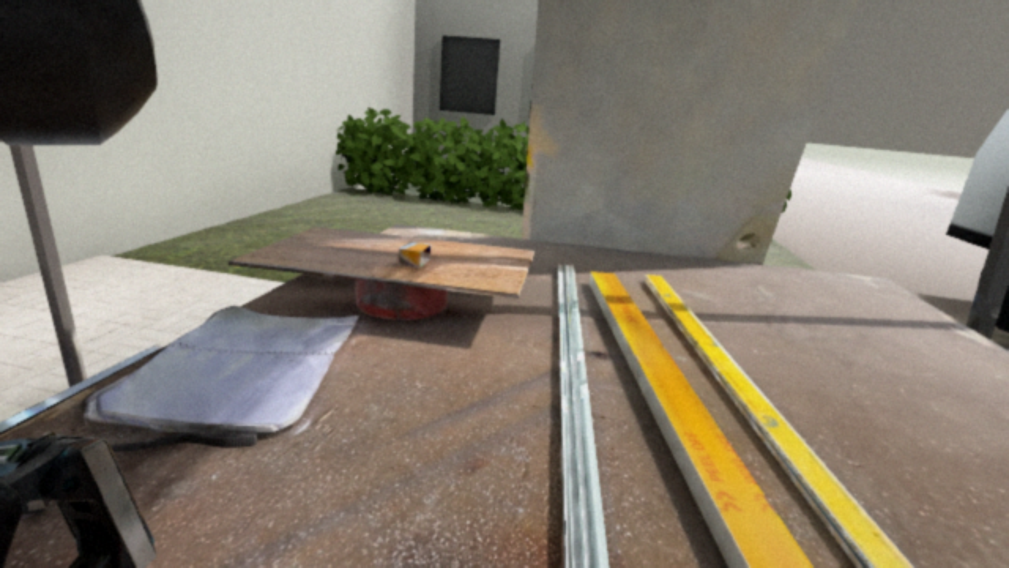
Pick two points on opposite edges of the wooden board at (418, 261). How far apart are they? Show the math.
Real size ≈ 42.4 cm
Edge pixels: (268, 245), (526, 274)
Size in pixels = √((526 - 268)² + (274 - 245)²) = 260 px
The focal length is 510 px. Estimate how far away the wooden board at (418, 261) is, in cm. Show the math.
Depth = focal length × real size / size in pixels = 510 × 42.4 / 260 = 83.2 cm
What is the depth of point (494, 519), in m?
0.425
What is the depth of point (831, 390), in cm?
68.1
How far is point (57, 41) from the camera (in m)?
0.188
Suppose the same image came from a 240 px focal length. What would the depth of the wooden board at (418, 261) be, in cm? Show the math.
Depth = focal length × real size / size in pixels = 240 × 42.4 / 260 = 39.1 cm
